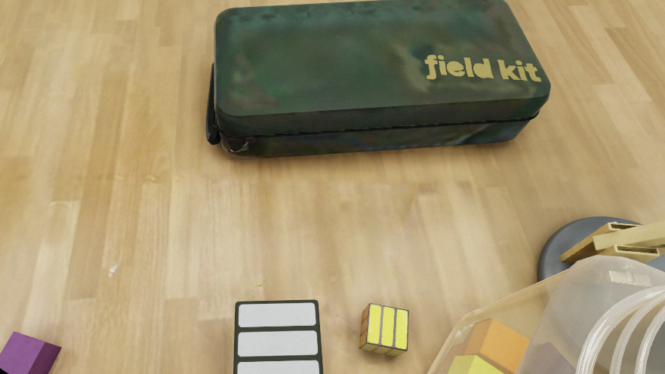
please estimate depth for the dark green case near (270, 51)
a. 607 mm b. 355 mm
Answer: b
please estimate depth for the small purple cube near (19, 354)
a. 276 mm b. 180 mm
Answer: a
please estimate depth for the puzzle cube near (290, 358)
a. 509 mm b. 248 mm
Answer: b
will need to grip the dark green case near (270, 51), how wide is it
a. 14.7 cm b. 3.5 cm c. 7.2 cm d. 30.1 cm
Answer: a
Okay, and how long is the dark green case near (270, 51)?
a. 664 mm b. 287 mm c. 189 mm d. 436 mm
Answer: b
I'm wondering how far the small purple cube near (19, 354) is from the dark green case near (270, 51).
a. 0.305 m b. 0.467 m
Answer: a
